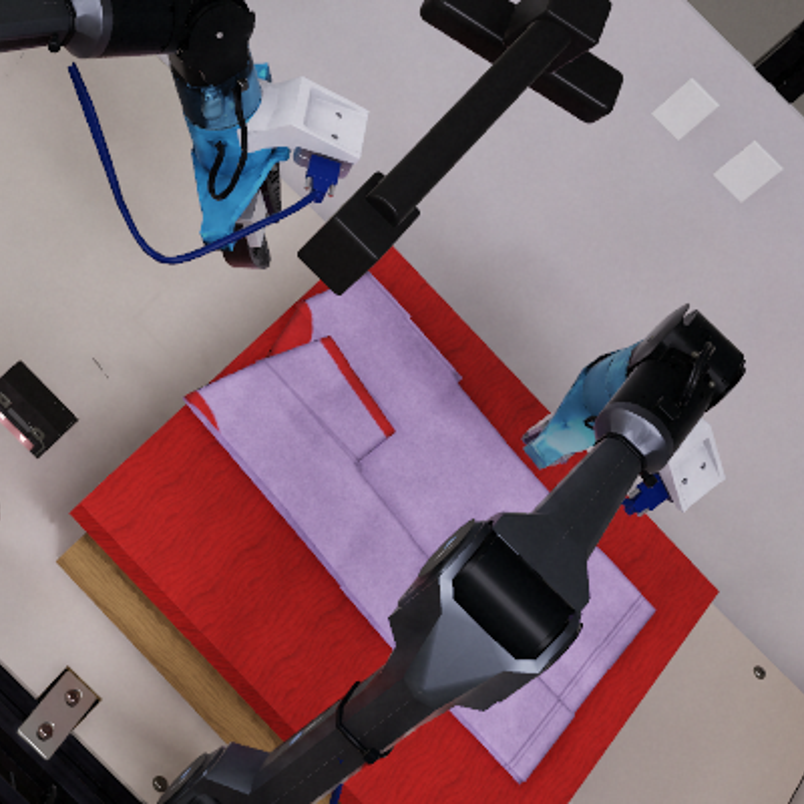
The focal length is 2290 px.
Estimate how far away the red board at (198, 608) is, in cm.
181.1
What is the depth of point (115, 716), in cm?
179.5
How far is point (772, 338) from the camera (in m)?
1.955
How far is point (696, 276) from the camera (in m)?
1.961
